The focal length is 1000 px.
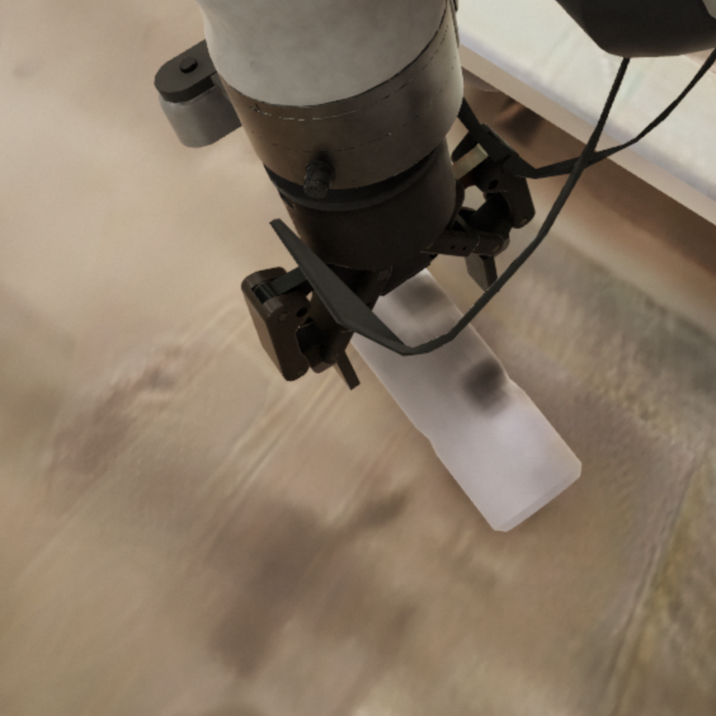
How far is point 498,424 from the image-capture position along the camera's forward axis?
539 mm

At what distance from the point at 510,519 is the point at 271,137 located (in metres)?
0.269

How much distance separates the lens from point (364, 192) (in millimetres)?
390

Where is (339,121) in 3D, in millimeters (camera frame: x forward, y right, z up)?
(342, -6, 81)

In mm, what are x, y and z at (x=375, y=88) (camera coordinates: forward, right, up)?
(334, 6, 91)

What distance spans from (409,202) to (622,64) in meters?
0.099

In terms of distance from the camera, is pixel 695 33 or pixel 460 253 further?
pixel 460 253

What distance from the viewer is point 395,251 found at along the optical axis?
422mm

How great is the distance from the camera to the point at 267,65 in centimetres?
32.7

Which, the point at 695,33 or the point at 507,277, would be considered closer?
the point at 695,33

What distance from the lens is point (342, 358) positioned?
50.9cm

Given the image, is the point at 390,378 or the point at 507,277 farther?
the point at 390,378

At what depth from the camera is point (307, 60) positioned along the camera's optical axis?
0.322 meters

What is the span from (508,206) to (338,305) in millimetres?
134

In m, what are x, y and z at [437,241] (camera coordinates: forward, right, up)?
(0.468, 0.037, 0.055)

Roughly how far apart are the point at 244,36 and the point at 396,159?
7.5 centimetres

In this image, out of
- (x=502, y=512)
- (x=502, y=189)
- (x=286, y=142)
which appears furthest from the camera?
(x=502, y=512)

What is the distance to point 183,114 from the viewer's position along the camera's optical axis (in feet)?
1.443

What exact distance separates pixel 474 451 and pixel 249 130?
0.241m

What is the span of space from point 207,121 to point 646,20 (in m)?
0.230

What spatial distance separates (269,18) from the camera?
30.5cm

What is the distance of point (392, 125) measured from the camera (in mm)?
350

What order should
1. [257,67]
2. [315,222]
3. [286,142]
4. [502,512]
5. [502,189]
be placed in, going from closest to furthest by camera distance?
[257,67], [286,142], [315,222], [502,189], [502,512]
